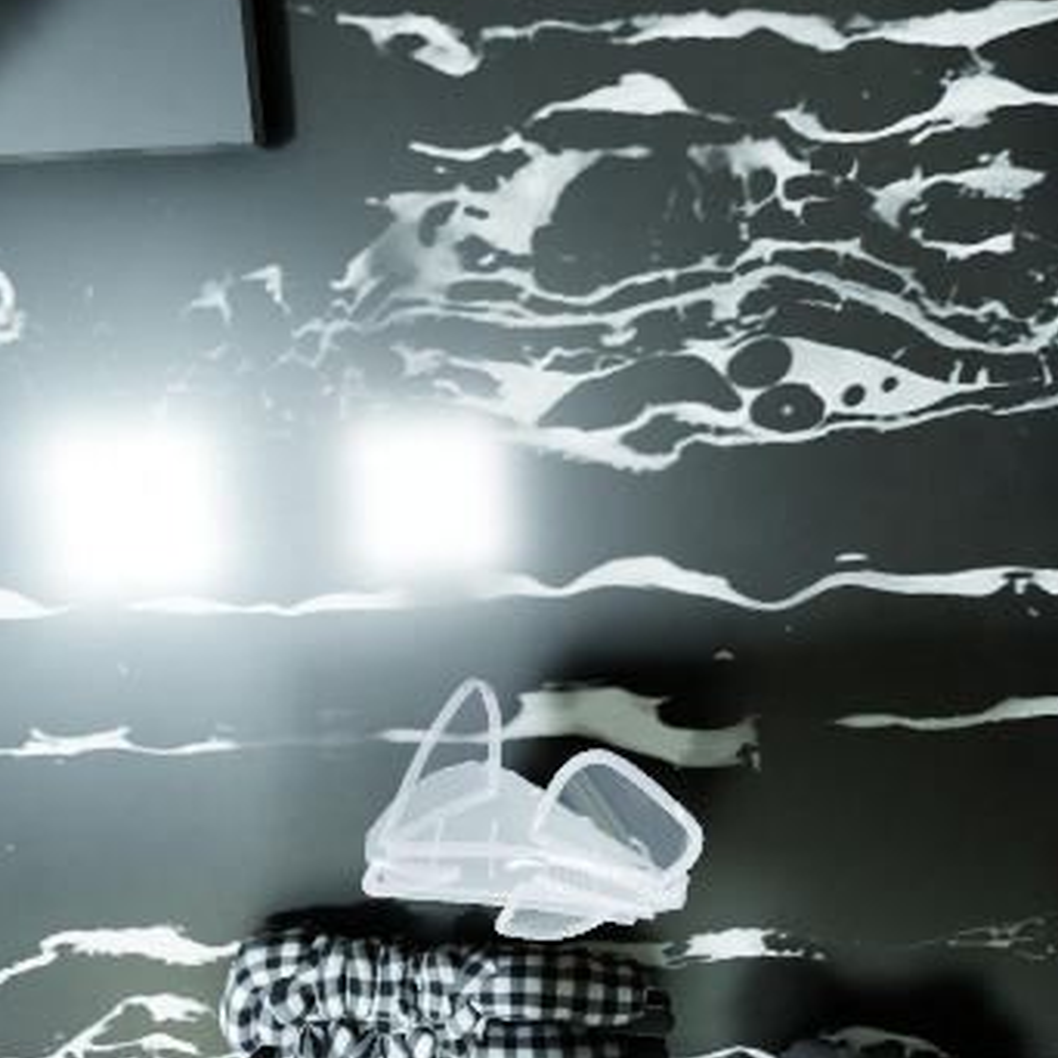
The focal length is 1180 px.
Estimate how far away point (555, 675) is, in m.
0.251
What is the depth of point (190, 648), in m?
0.250
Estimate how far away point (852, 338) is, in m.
0.231
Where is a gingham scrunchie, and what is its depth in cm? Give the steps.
Location: (549, 997)
Opposite edges: (220, 1004), (664, 1044)
Span in pixels = sqrt((664 - 220)^2 + (1044 - 1004)^2) = 446 px
True span: about 9.6 cm
Depth = focal length * true span / span in pixels = 1180 * 9.6 / 446 = 25.4 cm
